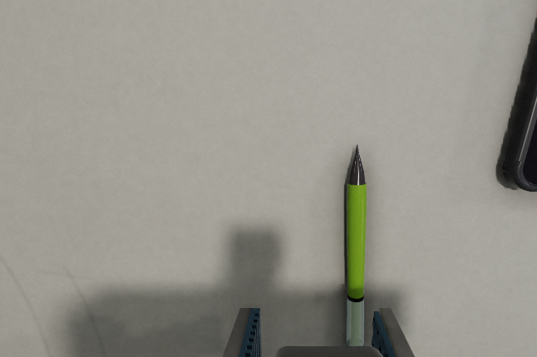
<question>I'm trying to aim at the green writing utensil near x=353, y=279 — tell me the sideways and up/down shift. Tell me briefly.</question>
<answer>2.1 cm right and 1.2 cm up, then it's aligned.</answer>
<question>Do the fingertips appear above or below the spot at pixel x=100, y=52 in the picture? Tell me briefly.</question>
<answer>The fingertips appear below the spot at pixel x=100, y=52 in the picture.</answer>
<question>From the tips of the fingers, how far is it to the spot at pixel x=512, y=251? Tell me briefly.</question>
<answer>11.4 cm in a straight line.</answer>
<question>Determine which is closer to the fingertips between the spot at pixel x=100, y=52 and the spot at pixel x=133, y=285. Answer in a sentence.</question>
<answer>My pick is the spot at pixel x=133, y=285.</answer>
